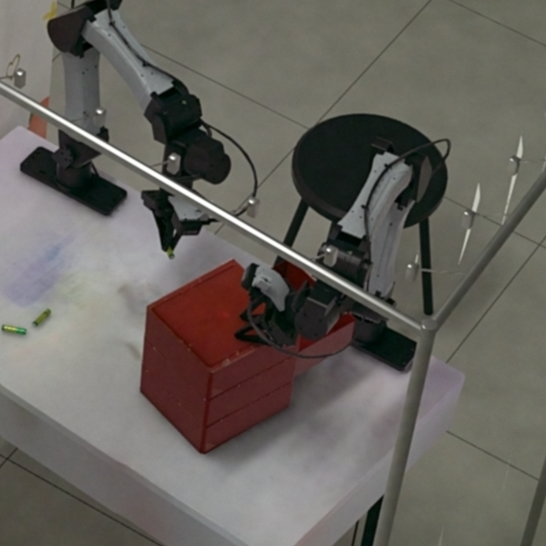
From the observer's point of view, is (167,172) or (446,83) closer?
(167,172)

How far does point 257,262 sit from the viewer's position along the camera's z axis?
15.705 feet

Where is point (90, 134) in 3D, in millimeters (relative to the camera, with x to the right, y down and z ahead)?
(-261, -198, 3803)

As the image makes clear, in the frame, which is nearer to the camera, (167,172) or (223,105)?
(167,172)

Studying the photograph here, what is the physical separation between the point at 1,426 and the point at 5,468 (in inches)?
29.04

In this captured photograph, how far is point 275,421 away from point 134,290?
37.7 cm

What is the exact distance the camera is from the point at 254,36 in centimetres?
630.6

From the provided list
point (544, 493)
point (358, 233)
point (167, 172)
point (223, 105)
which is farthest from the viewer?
point (223, 105)

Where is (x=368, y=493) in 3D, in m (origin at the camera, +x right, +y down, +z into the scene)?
(0.164, 0.379, 4.560)

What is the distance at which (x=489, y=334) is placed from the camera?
18.811 ft

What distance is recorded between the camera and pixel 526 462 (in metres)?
5.501

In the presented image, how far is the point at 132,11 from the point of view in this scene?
20.739 feet

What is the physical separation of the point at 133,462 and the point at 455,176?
1.816 metres

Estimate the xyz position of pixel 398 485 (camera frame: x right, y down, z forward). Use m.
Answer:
(0.182, 0.308, 3.849)

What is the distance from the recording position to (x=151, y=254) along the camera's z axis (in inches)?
187.91

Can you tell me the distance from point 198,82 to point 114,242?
145.1 centimetres

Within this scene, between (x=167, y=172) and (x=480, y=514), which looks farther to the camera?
(x=480, y=514)

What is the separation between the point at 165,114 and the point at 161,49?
179.8 cm

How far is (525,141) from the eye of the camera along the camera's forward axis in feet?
20.202

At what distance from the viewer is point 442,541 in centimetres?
533.6

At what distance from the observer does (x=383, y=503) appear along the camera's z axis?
3.890 metres

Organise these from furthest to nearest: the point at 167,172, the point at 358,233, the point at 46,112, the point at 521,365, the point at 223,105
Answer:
the point at 223,105
the point at 521,365
the point at 167,172
the point at 358,233
the point at 46,112

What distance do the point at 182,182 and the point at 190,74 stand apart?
1.745m
